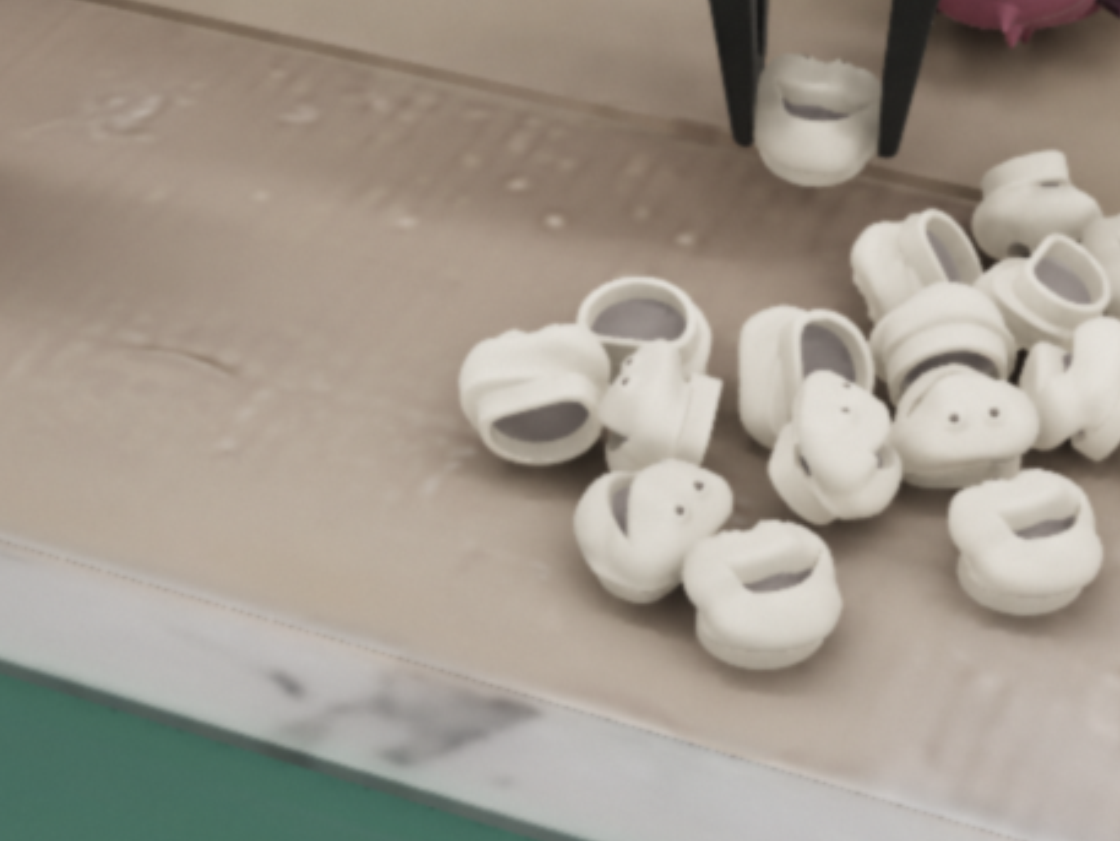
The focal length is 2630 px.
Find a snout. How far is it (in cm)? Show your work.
Pixel: (802, 126)
Endpoints: (811, 185), (822, 61)
Apparent size = sqrt((822 - 811)^2 + (185 - 61)^2) = 124 px
Physical size: about 2.3 cm
Depth = focal length * physical size / apparent size = 2630 * 2.3 / 124 = 48.8 cm
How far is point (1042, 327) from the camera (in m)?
0.47
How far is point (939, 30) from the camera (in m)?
0.57
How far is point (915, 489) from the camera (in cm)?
45.9
